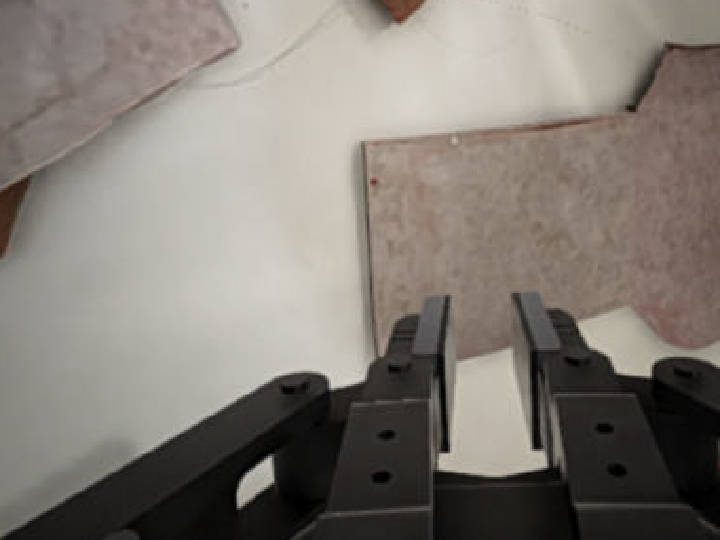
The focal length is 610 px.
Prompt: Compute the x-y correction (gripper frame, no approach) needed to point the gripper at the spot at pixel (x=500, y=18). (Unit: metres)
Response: right: 0.008; up: 0.087

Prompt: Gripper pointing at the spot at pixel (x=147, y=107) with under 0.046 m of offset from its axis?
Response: nope

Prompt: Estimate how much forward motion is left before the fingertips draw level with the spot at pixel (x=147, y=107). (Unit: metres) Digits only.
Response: 0.039

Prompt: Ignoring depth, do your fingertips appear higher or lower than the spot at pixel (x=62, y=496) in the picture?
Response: higher

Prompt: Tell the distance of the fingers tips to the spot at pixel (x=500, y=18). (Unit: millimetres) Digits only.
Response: 132

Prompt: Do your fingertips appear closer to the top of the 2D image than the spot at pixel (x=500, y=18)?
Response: nope

